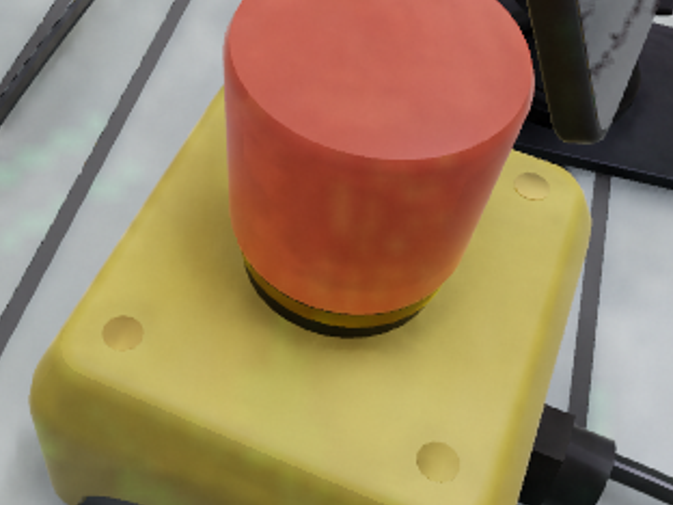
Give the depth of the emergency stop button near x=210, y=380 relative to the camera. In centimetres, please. About 14.2cm.
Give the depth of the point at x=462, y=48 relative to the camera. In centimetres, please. About 11.8cm.
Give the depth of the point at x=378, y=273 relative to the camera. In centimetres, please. About 12.8cm.
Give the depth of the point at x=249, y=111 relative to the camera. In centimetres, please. About 11.3cm.
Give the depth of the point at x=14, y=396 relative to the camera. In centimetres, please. About 19.6cm.
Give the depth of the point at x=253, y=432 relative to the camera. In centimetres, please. About 13.8cm.
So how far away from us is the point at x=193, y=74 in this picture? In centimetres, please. About 25.3cm.
